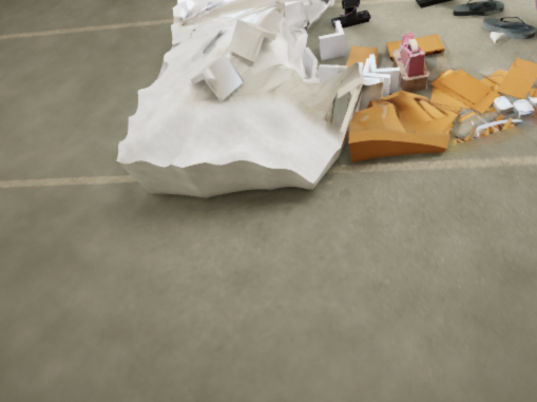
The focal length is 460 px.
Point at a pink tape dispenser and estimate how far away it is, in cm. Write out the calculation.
Pixel: (403, 57)
Endpoints: (403, 37), (416, 91)
Span in pixels = √((416 − 403)² + (91 − 37)²) = 56 px
Actual span ≈ 24.6 cm
Depth = focal length × actual span / span in pixels = 460 × 24.6 / 56 = 202.1 cm
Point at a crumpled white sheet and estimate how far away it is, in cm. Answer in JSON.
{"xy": [219, 19], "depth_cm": 207.2}
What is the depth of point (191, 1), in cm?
225.4
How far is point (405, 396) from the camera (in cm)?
134.7
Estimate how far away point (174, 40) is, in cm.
208.6
